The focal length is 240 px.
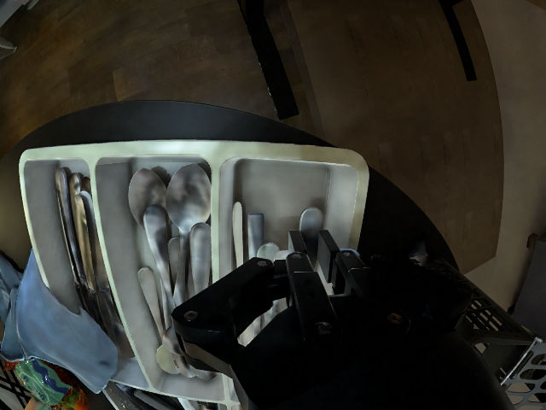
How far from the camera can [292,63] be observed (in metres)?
0.812

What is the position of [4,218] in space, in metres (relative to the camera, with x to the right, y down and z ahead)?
(-0.361, 0.018, 0.180)

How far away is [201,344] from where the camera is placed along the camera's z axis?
0.074 meters

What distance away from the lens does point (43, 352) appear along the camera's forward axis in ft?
0.528

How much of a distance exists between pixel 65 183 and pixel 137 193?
0.085 metres

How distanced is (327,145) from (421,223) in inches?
5.01

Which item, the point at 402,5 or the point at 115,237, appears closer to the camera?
the point at 115,237

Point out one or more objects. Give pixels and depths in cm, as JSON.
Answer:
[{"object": "light blue towel", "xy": [51, 336], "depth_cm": 15.4}, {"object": "spoon", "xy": [158, 236], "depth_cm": 18.4}, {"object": "knife", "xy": [81, 219], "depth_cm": 17.1}]

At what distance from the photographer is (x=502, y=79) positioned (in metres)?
0.830

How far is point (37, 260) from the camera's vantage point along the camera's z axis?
15.0 centimetres

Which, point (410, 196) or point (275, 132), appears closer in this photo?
point (275, 132)

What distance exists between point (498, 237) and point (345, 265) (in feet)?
5.866

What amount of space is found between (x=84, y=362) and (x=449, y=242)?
1.476 metres

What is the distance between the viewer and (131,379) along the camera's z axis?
0.210 metres

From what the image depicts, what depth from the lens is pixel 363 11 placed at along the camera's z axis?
2.451ft

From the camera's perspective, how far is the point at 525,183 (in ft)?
3.327

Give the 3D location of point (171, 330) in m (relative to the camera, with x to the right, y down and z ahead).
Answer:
(-0.099, 0.122, 0.198)

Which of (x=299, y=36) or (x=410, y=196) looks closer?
(x=299, y=36)
